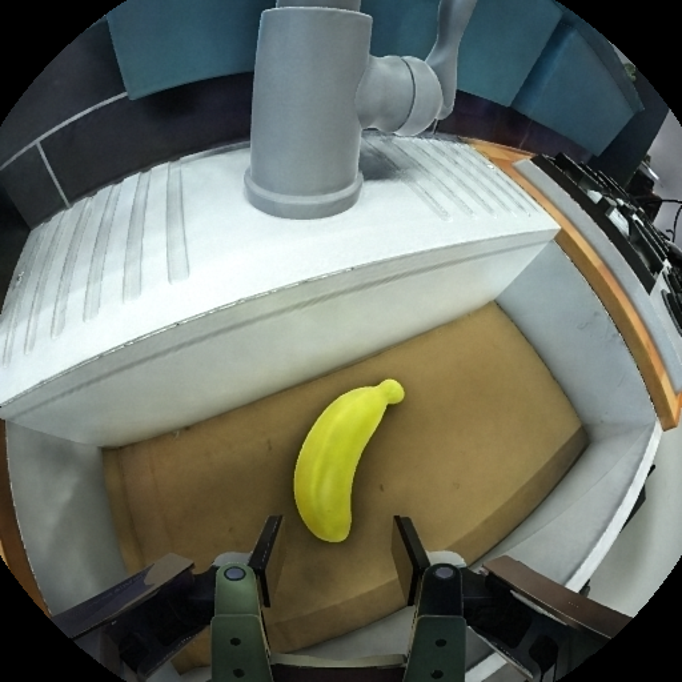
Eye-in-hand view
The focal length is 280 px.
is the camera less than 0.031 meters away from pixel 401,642 no
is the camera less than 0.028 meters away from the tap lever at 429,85 no
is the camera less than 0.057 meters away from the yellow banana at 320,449 no
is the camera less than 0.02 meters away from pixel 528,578 no
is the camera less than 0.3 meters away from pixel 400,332 yes
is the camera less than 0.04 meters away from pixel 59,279 no
